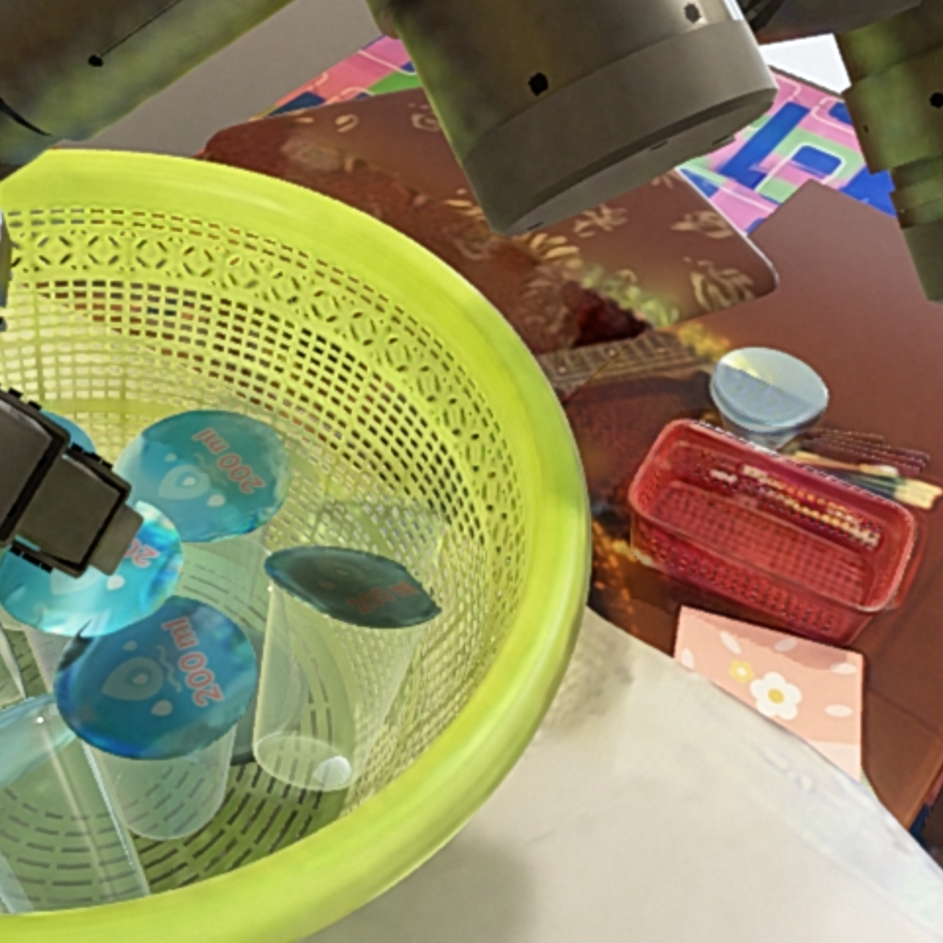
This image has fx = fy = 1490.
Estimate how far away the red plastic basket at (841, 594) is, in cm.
119.7
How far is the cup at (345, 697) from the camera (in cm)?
57.4
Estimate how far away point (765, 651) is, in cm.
121.5
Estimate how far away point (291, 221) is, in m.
0.610
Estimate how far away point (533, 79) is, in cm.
28.5
